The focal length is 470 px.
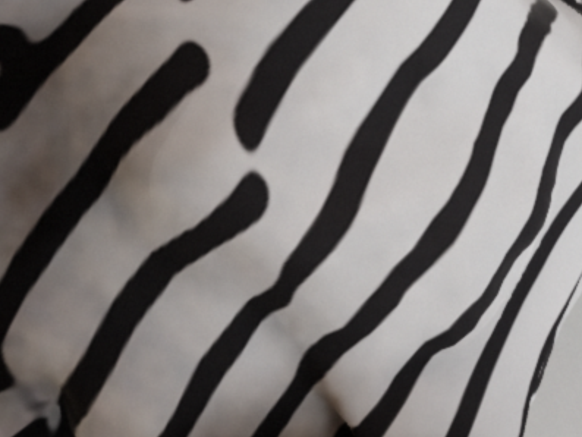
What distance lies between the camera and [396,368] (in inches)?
3.18

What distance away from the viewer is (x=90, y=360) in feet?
0.235

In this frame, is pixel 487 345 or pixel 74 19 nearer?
pixel 74 19

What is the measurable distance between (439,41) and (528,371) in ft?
0.247

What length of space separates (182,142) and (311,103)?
2.0 centimetres

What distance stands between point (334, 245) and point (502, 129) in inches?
1.55

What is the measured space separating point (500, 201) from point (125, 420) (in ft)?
0.251

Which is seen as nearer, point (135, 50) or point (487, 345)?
point (135, 50)

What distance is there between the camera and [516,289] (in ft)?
0.310

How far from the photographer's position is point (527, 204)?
0.257 feet

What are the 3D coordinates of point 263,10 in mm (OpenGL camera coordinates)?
(-5, 32, -67)

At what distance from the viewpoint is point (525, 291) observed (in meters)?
0.096

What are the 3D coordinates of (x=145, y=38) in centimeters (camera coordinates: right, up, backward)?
(-2.3, 2.7, -6.6)

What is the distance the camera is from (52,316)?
7.0cm

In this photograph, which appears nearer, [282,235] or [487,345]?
[282,235]

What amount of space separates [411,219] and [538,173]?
3.1 centimetres

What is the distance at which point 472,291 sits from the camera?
76 mm

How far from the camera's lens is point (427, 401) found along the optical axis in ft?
0.270

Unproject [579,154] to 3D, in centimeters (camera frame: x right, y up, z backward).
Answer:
(6.4, 1.5, -8.9)

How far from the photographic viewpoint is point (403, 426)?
80 millimetres
